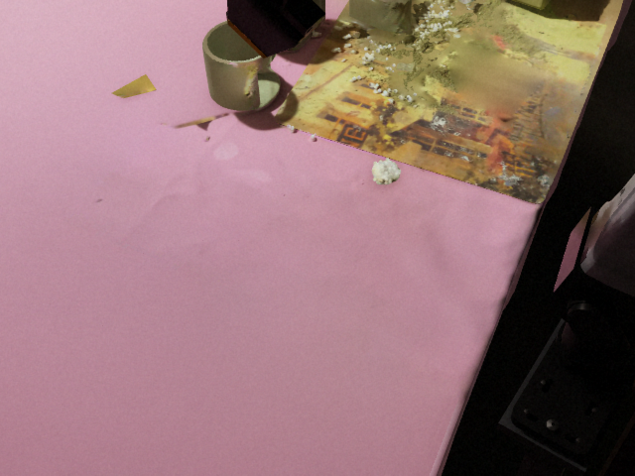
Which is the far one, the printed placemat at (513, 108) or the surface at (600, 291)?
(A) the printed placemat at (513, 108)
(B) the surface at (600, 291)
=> (A)
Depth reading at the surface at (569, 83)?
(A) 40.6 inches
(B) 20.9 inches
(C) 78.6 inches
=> (A)
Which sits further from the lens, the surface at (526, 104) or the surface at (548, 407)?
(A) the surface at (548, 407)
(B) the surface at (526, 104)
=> (B)
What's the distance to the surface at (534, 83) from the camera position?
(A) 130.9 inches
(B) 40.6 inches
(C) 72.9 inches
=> (B)
